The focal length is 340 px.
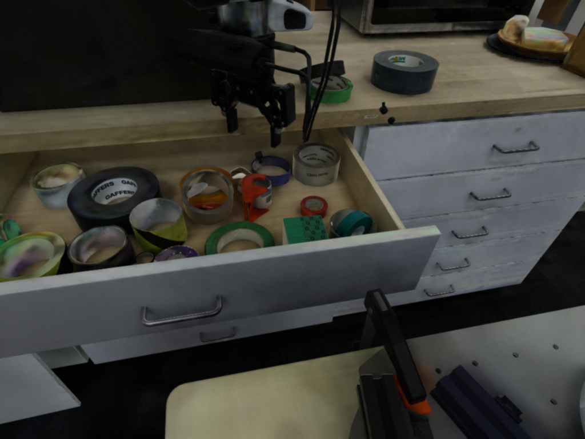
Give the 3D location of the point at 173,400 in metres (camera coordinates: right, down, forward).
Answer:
(-0.095, 0.144, 0.275)

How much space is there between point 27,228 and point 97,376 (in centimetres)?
73.3

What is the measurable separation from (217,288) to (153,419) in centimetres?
83.5

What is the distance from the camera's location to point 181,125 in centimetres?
62.1

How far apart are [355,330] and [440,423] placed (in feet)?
3.523

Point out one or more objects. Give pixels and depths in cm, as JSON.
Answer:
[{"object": "drawer", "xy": [565, 177], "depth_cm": 95.5}, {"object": "narrow dark tape roll", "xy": [101, 235], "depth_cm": 57.8}, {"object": "wide green tape", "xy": [233, 232], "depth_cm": 60.6}, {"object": "red packing tape dispenser", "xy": [256, 204], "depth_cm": 67.6}, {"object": "grey tape roll", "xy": [387, 68], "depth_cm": 71.7}]

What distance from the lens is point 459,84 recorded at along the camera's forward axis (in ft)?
2.575

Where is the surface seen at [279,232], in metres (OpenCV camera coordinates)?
(-0.025, 0.024, 0.640)

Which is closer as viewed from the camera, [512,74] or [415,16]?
[512,74]

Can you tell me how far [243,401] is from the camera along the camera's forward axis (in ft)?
0.903

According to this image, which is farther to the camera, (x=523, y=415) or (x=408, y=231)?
(x=408, y=231)

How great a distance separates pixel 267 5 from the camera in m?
0.432

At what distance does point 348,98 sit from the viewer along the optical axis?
2.308 feet

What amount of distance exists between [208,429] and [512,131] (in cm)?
86.7

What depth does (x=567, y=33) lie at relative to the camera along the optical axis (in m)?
0.994

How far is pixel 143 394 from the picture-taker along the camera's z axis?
110.7cm

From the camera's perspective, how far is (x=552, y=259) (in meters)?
1.588

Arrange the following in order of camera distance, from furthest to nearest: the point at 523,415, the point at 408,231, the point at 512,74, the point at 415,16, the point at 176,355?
the point at 176,355 → the point at 415,16 → the point at 512,74 → the point at 408,231 → the point at 523,415
